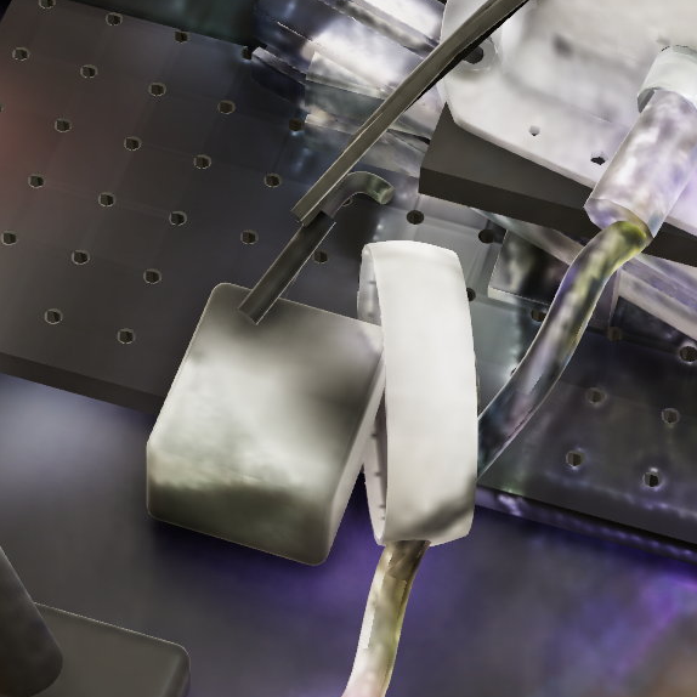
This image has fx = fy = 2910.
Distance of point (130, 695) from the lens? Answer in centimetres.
86.3
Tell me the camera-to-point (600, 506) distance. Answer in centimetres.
91.7
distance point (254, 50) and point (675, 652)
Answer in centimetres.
26.9
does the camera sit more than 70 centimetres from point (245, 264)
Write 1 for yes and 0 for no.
1
